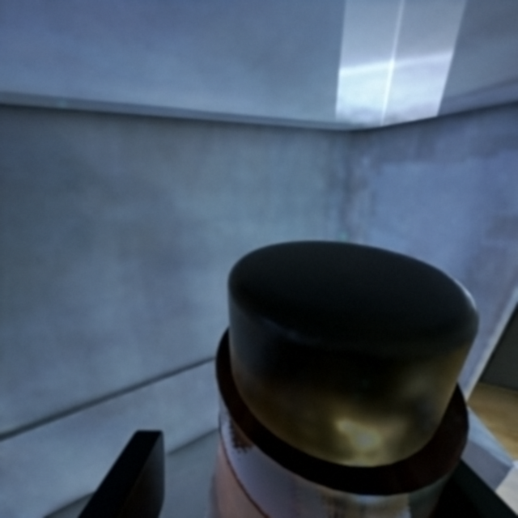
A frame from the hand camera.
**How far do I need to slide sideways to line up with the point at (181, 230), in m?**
0.061 metres to the left

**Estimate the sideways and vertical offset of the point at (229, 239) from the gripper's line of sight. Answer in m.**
0.030 metres to the left and 0.066 metres up

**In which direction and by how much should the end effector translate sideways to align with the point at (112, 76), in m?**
0.057 metres to the left

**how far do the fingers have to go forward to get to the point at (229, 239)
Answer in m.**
0.108 metres

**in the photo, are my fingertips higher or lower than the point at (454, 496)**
higher

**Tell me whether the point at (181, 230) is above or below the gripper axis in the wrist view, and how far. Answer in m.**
0.071 metres up

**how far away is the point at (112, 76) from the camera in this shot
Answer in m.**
0.073 metres

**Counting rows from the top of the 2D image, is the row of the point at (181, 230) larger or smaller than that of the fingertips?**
smaller

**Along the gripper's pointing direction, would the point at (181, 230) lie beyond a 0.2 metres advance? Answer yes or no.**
no

